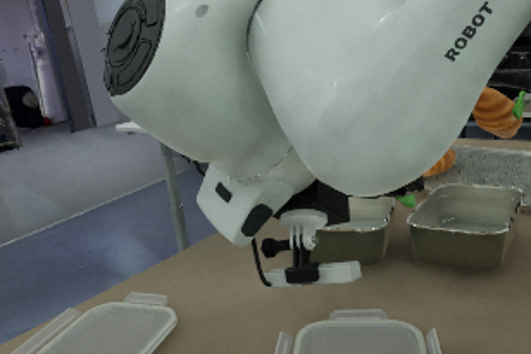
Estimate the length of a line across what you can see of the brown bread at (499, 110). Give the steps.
Actual size ≈ 6.3 cm
Edge pixels: (489, 132), (506, 97)
Size in the image = sqrt((506 - 489)^2 + (132 - 97)^2) = 39 px
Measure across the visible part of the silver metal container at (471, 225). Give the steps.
Actual size ≈ 14.0 cm
Edge pixels: (407, 220), (515, 231)
Size in the image = sqrt((515 - 407)^2 + (231 - 220)^2) = 109 px
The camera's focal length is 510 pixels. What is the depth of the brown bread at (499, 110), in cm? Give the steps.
Depth = focal length * actual size / size in the image = 510 * 6.3 / 39 = 82.4 cm
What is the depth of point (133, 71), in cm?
28.5
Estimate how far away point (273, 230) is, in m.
0.886
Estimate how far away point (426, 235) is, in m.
0.674
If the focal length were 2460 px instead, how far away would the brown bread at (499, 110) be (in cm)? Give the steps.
Depth = focal length * actual size / size in the image = 2460 * 6.3 / 39 = 397.4 cm
